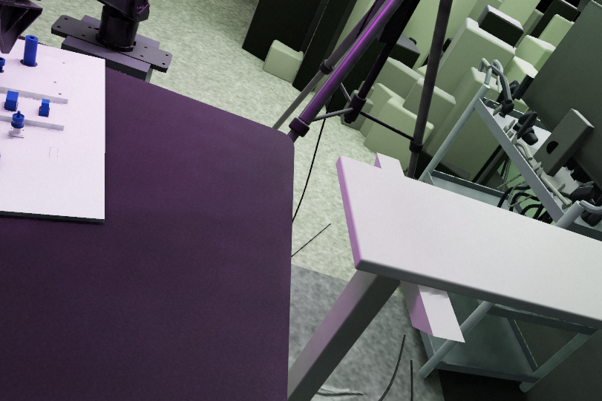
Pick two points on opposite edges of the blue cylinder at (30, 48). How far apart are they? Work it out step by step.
Actual span ≈ 4.4 cm
Edges: (28, 65), (32, 35)
Apparent span = √((32 - 28)² + (65 - 35)²) = 30 px
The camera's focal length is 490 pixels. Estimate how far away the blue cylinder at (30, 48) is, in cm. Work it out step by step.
Depth = focal length · actual span / apparent span = 490 · 4.4 / 30 = 71.9 cm
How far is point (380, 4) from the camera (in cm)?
122.9
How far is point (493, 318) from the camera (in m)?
1.928
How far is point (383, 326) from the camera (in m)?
1.735
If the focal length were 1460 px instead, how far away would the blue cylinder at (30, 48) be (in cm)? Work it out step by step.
Depth = focal length · actual span / apparent span = 1460 · 4.4 / 30 = 214.1 cm
